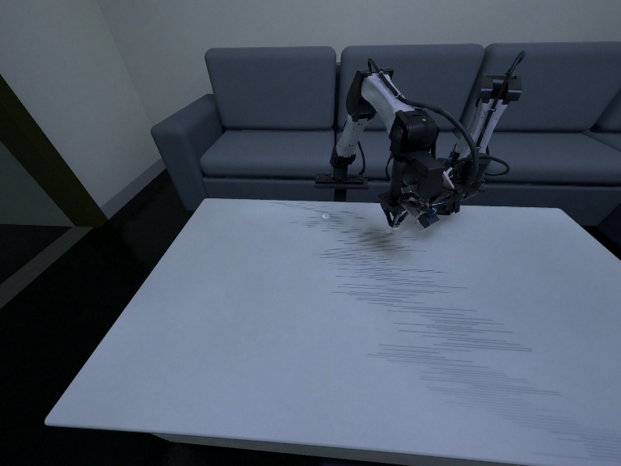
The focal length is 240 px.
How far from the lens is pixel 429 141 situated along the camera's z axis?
19.75 inches

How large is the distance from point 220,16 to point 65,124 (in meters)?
1.117

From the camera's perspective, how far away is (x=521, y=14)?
1.404 metres

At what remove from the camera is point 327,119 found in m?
1.505

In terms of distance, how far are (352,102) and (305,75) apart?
87.7 cm

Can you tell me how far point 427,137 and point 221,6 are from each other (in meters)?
1.739

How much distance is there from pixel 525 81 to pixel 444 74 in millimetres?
438

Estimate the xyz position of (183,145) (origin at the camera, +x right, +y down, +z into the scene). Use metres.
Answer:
(-0.668, -0.463, 1.269)

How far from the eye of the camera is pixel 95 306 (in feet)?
3.732

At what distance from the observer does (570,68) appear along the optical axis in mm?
1247

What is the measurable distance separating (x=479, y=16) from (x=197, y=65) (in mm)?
1821

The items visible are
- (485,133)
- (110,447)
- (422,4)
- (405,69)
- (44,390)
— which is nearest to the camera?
(485,133)

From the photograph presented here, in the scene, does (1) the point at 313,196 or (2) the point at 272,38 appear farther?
(2) the point at 272,38

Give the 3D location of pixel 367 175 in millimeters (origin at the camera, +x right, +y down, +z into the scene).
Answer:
(308, -313, 1300)

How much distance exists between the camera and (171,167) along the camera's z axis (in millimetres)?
1359

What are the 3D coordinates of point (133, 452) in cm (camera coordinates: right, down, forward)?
(-55.3, 68.4, 74.9)

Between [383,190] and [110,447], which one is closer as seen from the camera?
[110,447]

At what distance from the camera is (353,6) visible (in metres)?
1.437

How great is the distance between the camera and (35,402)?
853mm

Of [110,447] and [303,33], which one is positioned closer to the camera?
[110,447]

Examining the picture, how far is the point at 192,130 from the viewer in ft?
4.271

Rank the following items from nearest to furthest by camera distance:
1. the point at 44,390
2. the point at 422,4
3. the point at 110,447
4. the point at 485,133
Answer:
the point at 485,133 → the point at 110,447 → the point at 44,390 → the point at 422,4

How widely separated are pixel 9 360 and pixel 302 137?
1.689 meters
